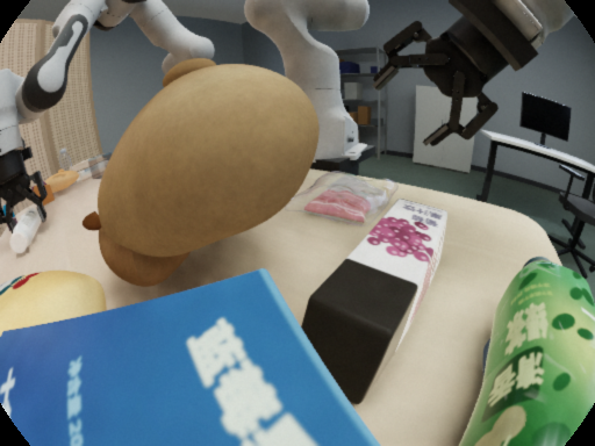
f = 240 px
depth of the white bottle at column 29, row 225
Approximately 0.252 metres.
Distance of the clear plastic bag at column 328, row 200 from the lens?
Approximately 0.280 metres.
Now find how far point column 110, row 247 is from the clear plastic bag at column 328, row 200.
Approximately 0.227 metres.
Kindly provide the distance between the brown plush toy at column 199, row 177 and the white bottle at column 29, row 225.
Approximately 0.501 metres.
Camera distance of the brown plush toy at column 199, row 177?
Approximately 0.095 metres.
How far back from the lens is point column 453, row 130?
Approximately 0.222 metres.
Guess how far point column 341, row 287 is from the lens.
Approximately 0.107 metres.
